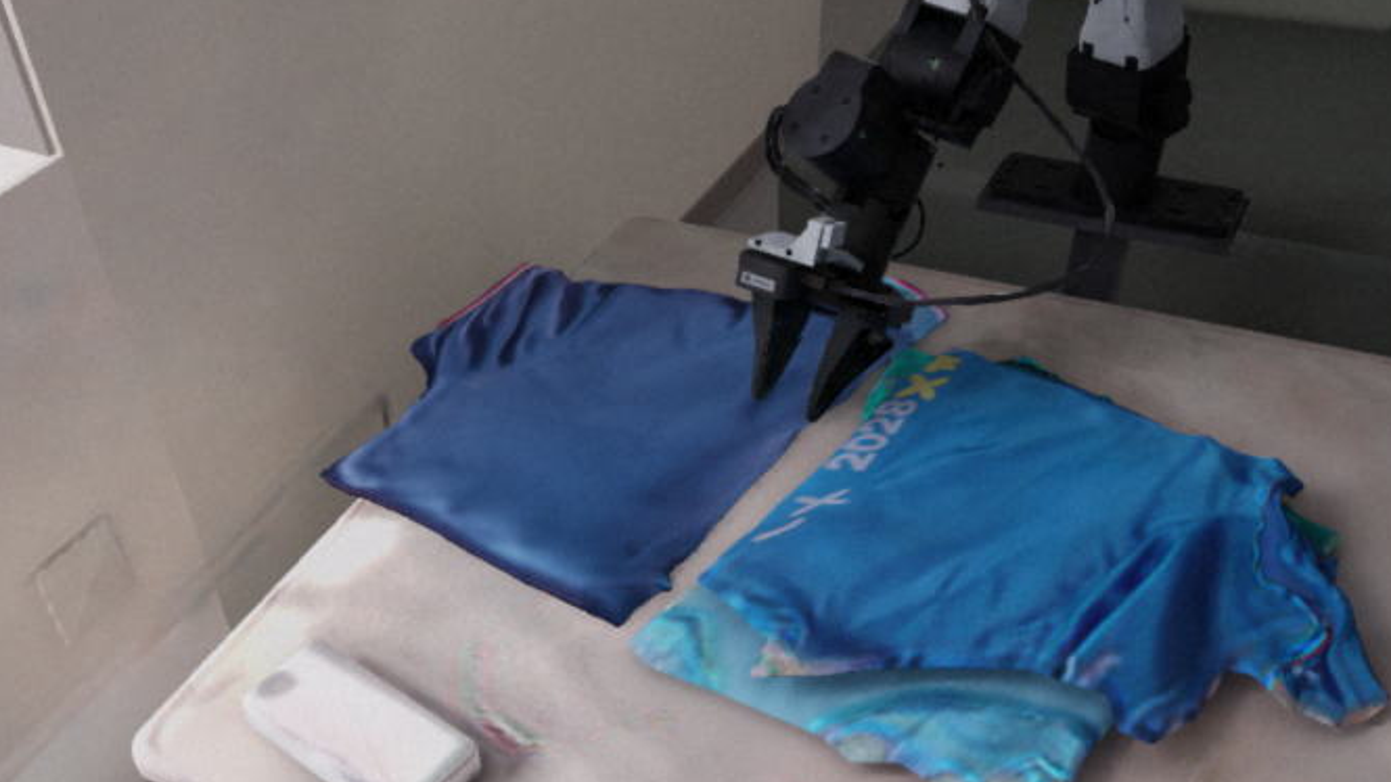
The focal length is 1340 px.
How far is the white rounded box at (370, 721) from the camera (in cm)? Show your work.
True span ≈ 6.9 cm
Opposite edges: (325, 781), (395, 689)
Apparent span = √((395 - 325)² + (781 - 689)²) = 116 px
Depth = focal length × true span / apparent span = 1340 × 6.9 / 116 = 79.7 cm
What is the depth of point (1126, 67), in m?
1.04
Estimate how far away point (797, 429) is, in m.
0.99
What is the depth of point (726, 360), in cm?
105.8
